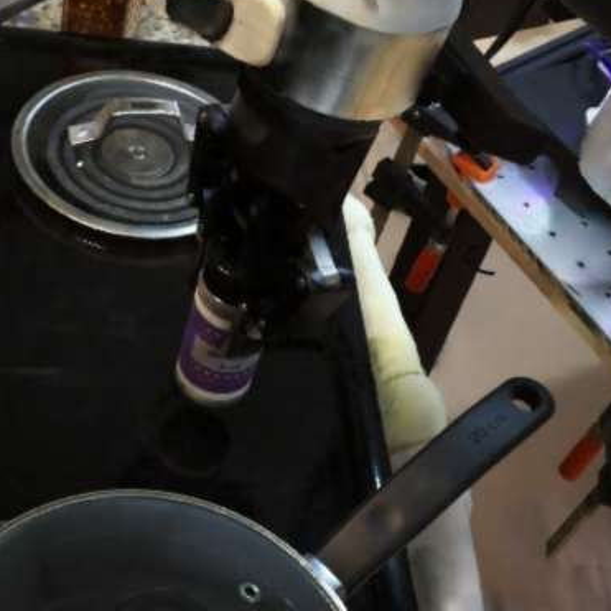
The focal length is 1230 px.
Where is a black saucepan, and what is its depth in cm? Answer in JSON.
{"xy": [371, 539], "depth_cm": 60.1}
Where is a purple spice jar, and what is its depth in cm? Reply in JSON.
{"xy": [218, 386], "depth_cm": 70.2}
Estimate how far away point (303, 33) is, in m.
0.51
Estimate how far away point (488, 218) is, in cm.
115.9
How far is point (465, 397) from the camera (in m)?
2.01
